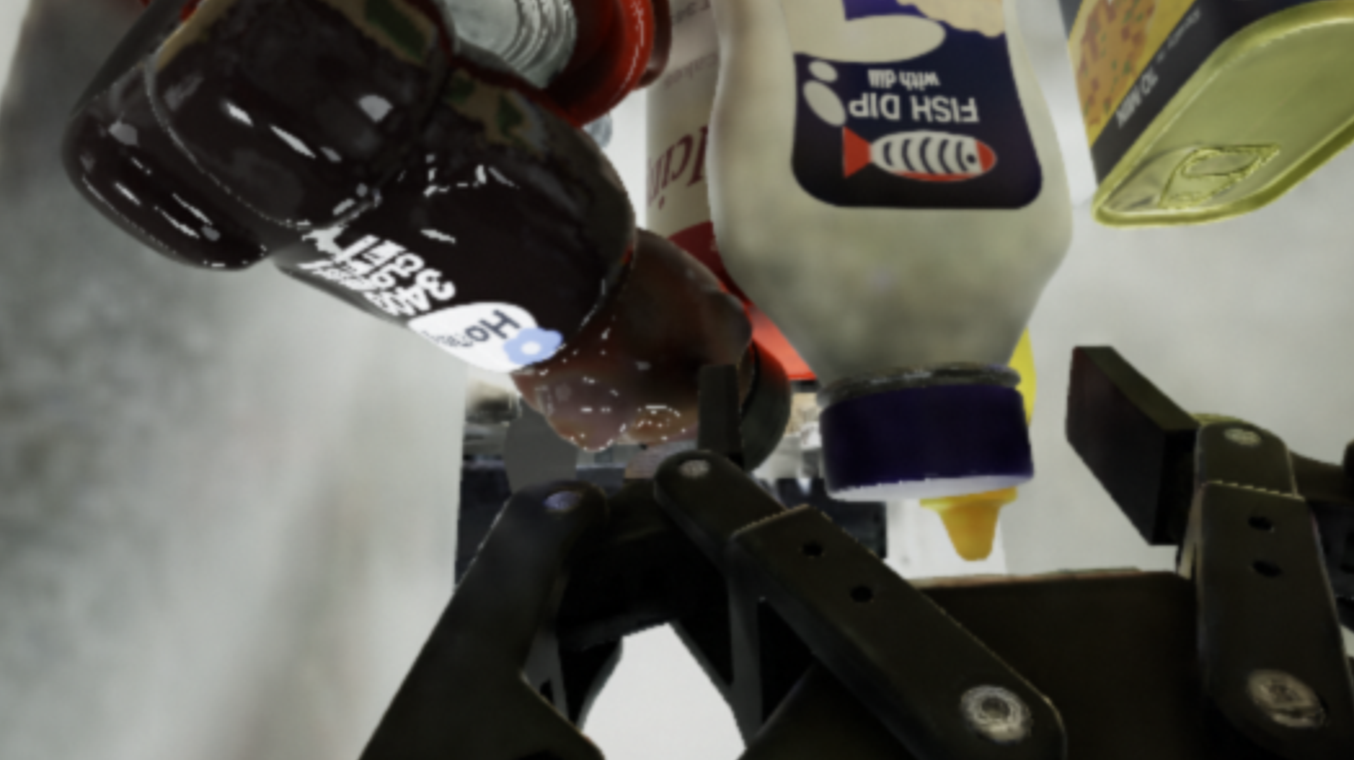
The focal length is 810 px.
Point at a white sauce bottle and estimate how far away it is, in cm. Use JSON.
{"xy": [879, 138], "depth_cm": 16.1}
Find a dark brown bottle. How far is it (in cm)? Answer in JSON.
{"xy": [184, 135], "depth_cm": 10.4}
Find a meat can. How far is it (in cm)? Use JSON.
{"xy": [1244, 19], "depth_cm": 17.4}
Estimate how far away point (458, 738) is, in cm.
7.5
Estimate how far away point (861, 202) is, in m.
0.155
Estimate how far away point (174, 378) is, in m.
0.160
